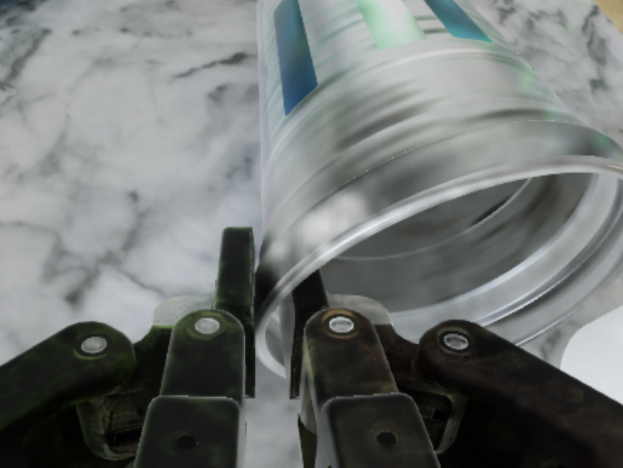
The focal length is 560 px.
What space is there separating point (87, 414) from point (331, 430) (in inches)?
1.66

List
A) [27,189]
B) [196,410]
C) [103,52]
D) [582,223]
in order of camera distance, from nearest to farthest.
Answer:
[196,410]
[582,223]
[27,189]
[103,52]

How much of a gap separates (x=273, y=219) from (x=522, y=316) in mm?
87

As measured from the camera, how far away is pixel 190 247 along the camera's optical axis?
17.7 cm

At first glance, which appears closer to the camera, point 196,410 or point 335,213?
point 196,410

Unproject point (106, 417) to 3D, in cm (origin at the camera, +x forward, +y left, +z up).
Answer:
(8.2, 3.2, -3.0)

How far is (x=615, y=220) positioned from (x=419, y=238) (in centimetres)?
6.7

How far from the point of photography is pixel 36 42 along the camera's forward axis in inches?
7.81

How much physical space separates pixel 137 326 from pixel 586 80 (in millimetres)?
232

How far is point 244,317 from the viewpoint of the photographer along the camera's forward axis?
0.099m

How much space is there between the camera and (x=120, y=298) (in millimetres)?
165

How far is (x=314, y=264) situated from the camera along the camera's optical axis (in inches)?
3.80

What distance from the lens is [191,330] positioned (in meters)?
0.088

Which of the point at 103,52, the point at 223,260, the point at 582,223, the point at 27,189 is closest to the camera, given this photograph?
the point at 223,260

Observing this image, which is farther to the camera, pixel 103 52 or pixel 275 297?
pixel 103 52

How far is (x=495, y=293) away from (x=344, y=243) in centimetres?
9.2

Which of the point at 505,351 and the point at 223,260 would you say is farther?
the point at 223,260

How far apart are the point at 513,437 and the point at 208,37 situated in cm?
18.5

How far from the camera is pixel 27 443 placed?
7.9 centimetres

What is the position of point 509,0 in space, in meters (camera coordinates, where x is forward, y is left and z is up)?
(0.263, -0.105, 0.118)

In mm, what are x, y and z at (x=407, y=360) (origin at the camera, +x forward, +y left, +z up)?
(94, -16, -21)

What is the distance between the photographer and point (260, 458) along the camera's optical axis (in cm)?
15.5

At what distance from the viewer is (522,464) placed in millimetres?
80
